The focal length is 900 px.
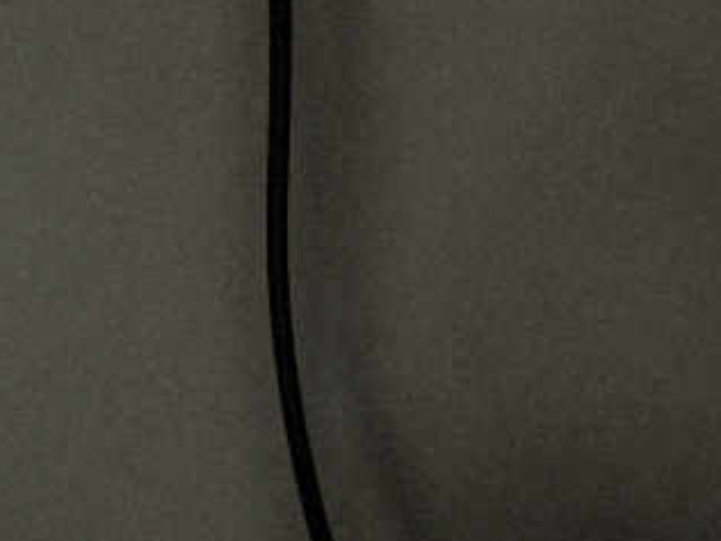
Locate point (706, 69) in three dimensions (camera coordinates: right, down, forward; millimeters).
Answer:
(61, -36, 158)

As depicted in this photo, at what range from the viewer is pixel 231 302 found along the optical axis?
6.37 inches

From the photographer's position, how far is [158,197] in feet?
0.53

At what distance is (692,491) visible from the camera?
158 millimetres

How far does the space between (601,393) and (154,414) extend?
0.08 m

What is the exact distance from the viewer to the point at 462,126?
160mm

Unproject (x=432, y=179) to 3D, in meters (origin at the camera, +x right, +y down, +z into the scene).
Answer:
(0.013, -0.016, 0.160)

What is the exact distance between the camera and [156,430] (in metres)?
0.16

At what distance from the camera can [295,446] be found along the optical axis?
0.14 meters

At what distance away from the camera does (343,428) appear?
161 mm

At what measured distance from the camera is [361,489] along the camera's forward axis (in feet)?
0.53

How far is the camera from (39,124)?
16.4 cm

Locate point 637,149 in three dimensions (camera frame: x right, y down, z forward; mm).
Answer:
(49, -21, 159)

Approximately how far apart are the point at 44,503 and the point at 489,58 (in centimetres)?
11.3
